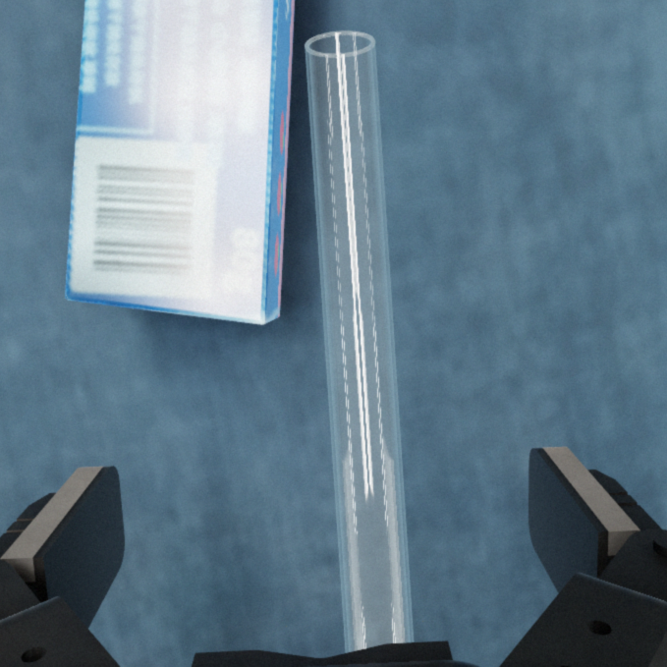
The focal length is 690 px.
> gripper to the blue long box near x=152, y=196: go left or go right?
Left
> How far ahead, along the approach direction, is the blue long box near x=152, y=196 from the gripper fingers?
1.8 centimetres
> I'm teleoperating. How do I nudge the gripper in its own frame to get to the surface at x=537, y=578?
6.4 centimetres to the right; 5.5 centimetres down; 5.1 centimetres forward
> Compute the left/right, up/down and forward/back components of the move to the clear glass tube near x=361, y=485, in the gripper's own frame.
1.0 centimetres to the right; 1.7 centimetres down; 3.7 centimetres forward
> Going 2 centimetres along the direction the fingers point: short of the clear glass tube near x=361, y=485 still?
Yep
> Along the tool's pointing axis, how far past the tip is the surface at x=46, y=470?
5.9 centimetres
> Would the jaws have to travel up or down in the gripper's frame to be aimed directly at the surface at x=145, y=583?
Down
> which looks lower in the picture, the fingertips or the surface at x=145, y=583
The surface at x=145, y=583
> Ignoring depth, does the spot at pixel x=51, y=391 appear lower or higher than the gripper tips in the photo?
Higher
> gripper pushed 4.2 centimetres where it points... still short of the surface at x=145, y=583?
Yep
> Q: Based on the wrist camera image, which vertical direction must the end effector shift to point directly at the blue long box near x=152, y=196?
Up
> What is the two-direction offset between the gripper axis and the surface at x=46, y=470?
8.5 centimetres to the left; 2.1 centimetres down
